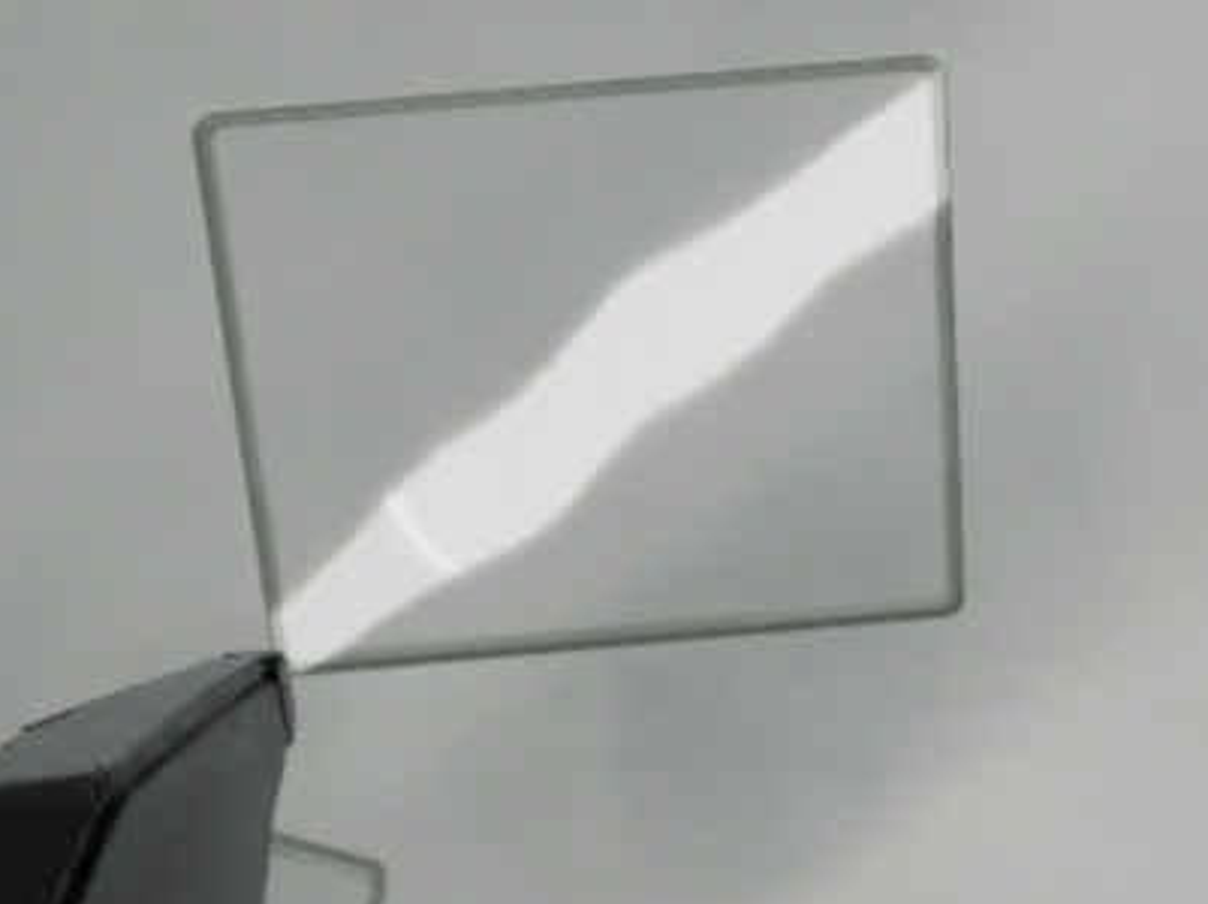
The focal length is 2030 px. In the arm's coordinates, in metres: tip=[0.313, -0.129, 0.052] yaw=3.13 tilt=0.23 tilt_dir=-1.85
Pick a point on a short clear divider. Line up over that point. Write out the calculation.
Short clear divider: pixel (465, 402)
Going straight down, the gripper lands at: (800, 479)
Offset right in the picture ≈ -0.023 m
Offset up in the picture ≈ 0.007 m
Picture right, in the arm's axes = (cos(yaw), sin(yaw)) = (cos(3.13), sin(3.13)) = (-1.000, 0.012)
Picture up, in the arm's axes = (-sin(yaw), cos(yaw)) = (-0.012, -1.000)
Move = offset right · picture right + offset up · picture up = -0.023 · (-1.000, 0.012) + 0.007 · (-0.012, -1.000) = (0.023, -0.007) m
Goal = tip + move = (0.313, -0.129) + (0.023, -0.007) = (0.336, -0.136) m
Length of the move = √(0.023² + (-0.007)²) = 0.024 m
Already lined up (within 0.02 m)? 0.024 ≥ 0.02, so no
